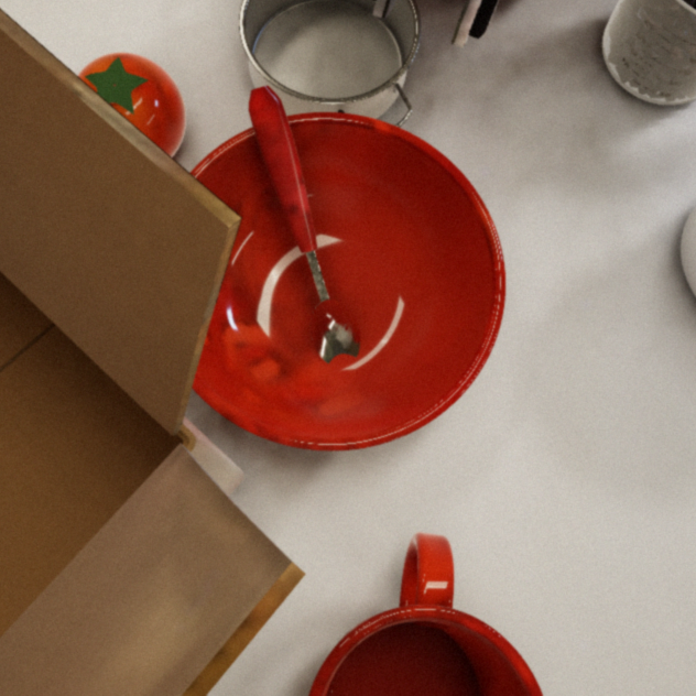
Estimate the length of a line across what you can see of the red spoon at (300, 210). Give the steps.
Physical span ≈ 13.6 cm
Edge pixels: (266, 85), (341, 354)
Span in the image = √((341 - 266)² + (354 - 85)²) = 279 px
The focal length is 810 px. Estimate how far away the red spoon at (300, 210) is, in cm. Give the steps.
Distance from the camera = focal length × physical span / span in the image = 810 × 13.6 / 279 = 39.5 cm
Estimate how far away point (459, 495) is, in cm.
39.4
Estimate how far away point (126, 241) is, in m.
0.172
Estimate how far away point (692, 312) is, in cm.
42.8
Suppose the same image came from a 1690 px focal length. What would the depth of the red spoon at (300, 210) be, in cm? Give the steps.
Distance from the camera = focal length × physical span / span in the image = 1690 × 13.6 / 279 = 82.4 cm
